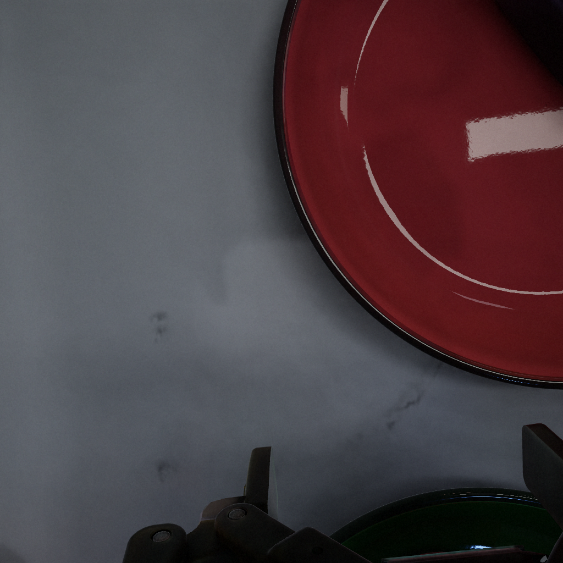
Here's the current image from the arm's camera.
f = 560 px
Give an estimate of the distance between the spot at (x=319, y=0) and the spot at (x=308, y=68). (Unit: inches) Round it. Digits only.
1
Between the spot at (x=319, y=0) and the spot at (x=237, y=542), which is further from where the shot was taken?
spot at (x=319, y=0)
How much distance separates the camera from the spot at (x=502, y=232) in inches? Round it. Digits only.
10
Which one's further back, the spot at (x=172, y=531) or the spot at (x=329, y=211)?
spot at (x=329, y=211)
